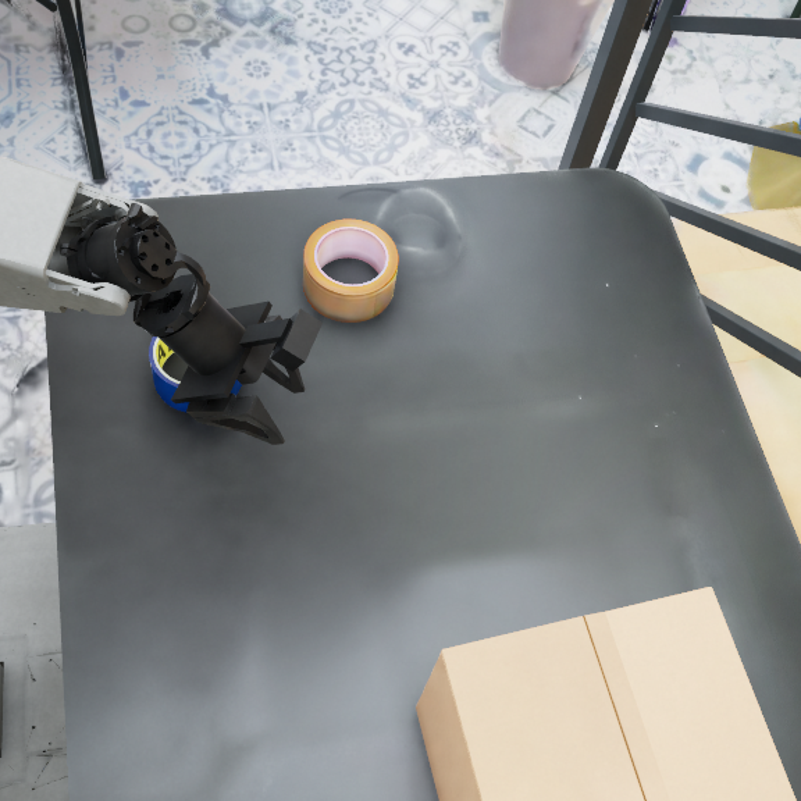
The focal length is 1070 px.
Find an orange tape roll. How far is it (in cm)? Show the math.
Position in the image: (353, 242)
Opposite edges: (351, 219), (351, 322)
Size in pixels = 322 - 219 = 103 px
Physical size ≈ 11.3 cm
Depth = focal length * physical size / size in pixels = 1070 * 11.3 / 103 = 117.4 cm
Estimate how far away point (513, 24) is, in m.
2.293
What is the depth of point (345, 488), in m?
1.066
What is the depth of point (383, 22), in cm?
244.3
